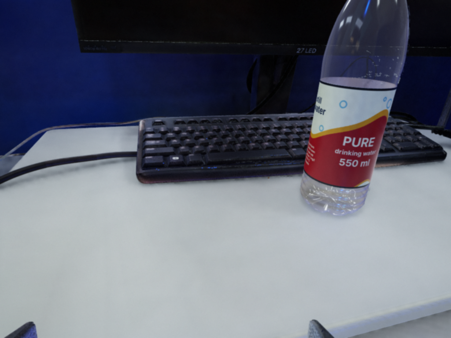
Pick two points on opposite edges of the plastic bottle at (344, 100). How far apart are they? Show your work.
Physical size ≈ 6.1 cm
Edge pixels: (317, 93), (389, 113)
Apparent size = √((389 - 317)² + (113 - 93)²) = 75 px
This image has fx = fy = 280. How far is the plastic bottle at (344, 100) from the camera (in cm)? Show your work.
Distance from the camera = focal length · physical size / apparent size = 280 · 6.1 / 75 = 22.8 cm
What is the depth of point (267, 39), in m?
0.398
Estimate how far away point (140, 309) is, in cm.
18.0
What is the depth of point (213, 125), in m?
0.420
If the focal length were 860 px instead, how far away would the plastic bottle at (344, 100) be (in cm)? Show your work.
Distance from the camera = focal length · physical size / apparent size = 860 · 6.1 / 75 = 69.9 cm
